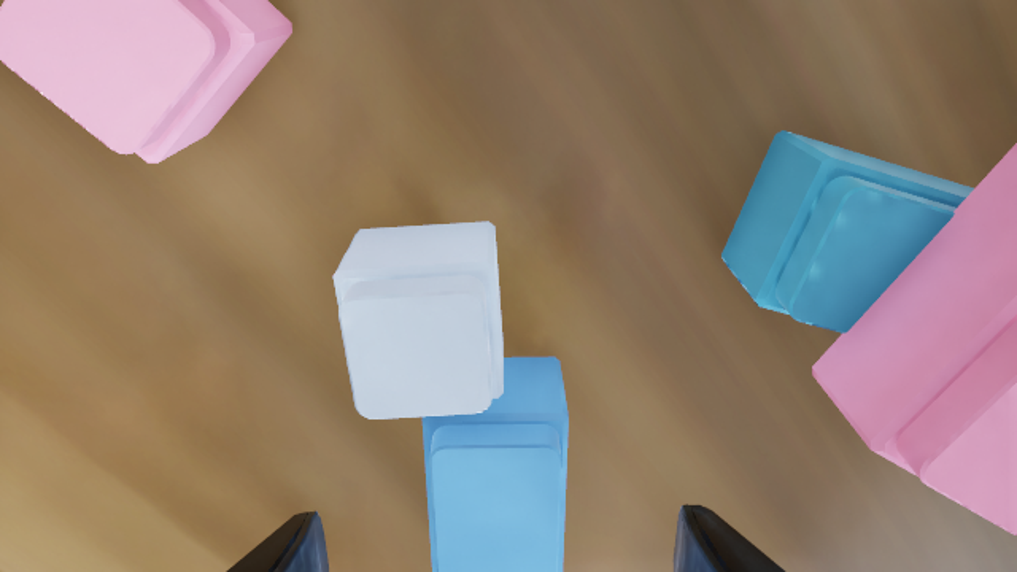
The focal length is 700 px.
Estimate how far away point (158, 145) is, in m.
0.078
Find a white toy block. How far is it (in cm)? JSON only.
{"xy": [423, 274], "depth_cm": 8.5}
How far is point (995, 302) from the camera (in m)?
0.068
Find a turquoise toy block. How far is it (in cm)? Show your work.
Pixel: (790, 229)
Endpoints: (745, 200), (909, 263)
Apparent size = √((909 - 745)² + (263 - 200)²) = 176 px
Real size ≈ 2.3 cm
Distance from the camera = focal length × real size / apparent size = 700 × 2.3 / 176 = 9.1 cm
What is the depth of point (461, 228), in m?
0.097
